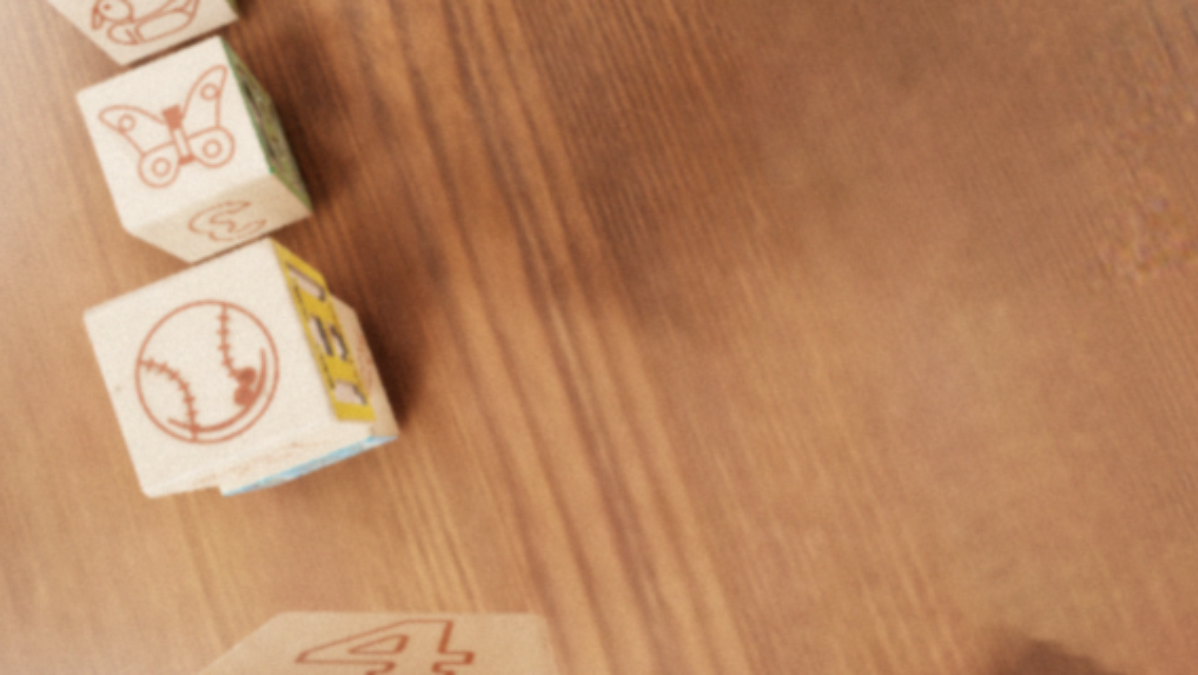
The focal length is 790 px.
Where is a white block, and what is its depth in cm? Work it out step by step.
Pixel: (192, 349)
Endpoints: (116, 412), (339, 324)
Size in the image = √((339 − 116)² + (412 − 324)²) = 240 px
Physical size ≈ 3.8 cm
Depth = focal length × physical size ÷ size in the image = 790 × 3.8 ÷ 240 = 12.5 cm
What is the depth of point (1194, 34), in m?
0.17
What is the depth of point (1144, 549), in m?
0.16
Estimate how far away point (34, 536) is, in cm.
17.3
